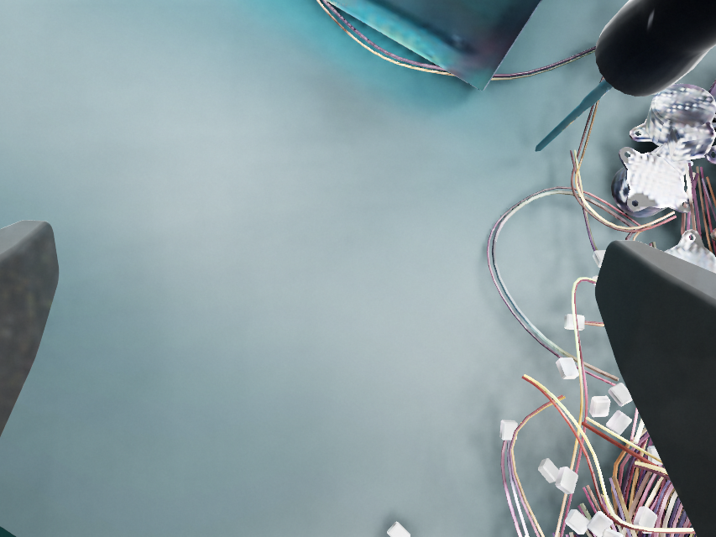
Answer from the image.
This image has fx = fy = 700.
Input: Quick check: fingertips to the motor seen at column 652, row 188, along the approach axis, how far? Measure in cm.
Output: approximately 16.2 centimetres
Input: Quick check: fingertips to the spot at column 604, row 191, along the approach axis, how far? Measure in cm.
Output: approximately 17.6 centimetres
Input: Quick check: fingertips to the spot at column 27, row 535, along the approach axis, how far? Measure in cm.
Output: approximately 7.5 centimetres
